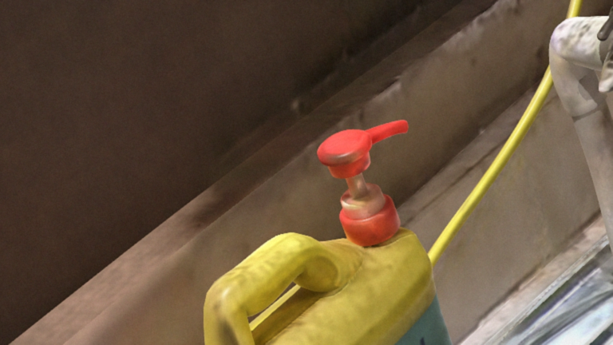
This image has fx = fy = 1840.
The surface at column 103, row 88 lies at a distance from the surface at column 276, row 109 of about 143 mm.
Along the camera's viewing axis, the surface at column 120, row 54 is 1112 mm out.
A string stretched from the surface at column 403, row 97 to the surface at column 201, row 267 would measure 197 mm.
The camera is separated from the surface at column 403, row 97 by 1241 mm.
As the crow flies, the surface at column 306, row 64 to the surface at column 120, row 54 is 154 mm.
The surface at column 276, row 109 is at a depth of 1207 mm.
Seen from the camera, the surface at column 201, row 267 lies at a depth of 1144 mm.
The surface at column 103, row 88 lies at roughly 1108 mm from the camera.
